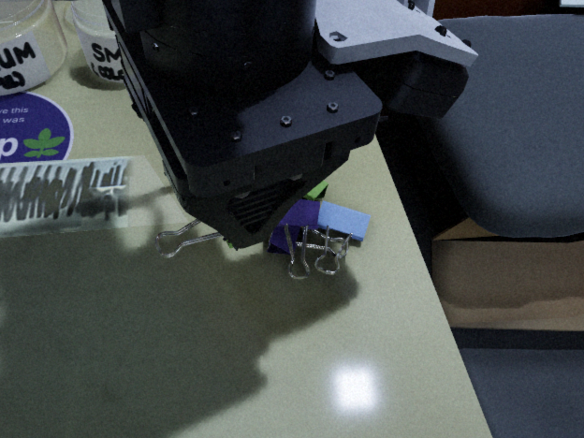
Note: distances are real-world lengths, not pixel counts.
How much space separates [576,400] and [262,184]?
56.3cm

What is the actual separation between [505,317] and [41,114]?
1.703 feet

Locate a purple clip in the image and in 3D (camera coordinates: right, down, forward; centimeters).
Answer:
[297,212], at (0.3, -0.4, 27.9)

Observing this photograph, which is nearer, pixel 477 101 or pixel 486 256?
pixel 477 101

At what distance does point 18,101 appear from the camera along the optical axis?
1.152ft

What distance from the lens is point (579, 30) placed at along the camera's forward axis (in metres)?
0.570

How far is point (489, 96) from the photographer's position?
492 mm

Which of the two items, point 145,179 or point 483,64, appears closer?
point 145,179

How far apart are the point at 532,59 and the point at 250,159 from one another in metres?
0.515

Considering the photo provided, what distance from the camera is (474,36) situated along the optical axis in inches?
21.69

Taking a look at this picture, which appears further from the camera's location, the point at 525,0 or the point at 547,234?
the point at 525,0

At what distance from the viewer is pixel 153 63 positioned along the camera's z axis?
0.471 ft

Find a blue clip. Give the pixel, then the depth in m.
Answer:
(357,222), 0.292 m

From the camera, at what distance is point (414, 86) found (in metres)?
0.173

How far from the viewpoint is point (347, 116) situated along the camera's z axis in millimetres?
140

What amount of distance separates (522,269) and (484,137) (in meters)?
0.187

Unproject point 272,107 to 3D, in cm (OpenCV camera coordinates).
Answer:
(-0.6, -3.4, 14.0)

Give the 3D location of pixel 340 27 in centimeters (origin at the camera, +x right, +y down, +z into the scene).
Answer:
(1.6, -6.4, 15.3)

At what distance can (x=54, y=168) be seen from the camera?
0.314 meters
